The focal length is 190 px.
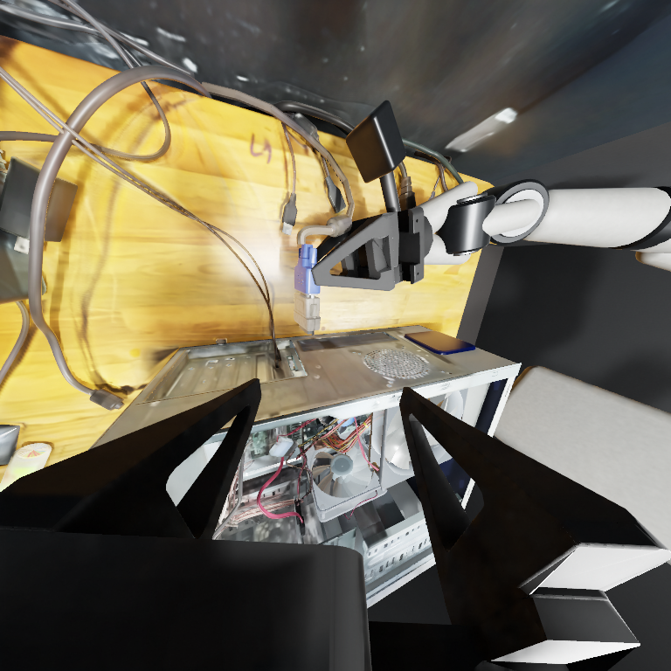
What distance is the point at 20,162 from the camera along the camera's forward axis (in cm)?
15.1

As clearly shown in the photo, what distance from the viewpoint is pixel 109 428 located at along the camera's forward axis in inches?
5.36

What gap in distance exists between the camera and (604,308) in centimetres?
110.5

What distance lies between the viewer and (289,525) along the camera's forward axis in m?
0.405

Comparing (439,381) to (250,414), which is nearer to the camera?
(250,414)

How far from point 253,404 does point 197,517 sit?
0.045m

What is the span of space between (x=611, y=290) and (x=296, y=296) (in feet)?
5.928

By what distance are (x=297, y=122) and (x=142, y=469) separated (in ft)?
1.053

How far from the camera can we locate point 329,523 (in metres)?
0.410

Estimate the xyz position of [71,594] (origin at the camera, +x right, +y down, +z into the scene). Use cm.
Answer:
(-3.8, 3.7, 2.8)

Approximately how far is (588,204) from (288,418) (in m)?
0.378

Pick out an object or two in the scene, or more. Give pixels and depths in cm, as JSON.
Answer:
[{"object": "blue vga connector", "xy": [307, 296], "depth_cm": 18.2}]

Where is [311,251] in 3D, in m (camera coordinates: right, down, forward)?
(-0.020, -0.071, 0.163)

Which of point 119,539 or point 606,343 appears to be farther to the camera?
point 606,343

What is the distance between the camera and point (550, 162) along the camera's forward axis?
0.333m

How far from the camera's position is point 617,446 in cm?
28.0

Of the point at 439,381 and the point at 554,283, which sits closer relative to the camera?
the point at 439,381

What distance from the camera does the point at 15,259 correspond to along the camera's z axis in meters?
0.173
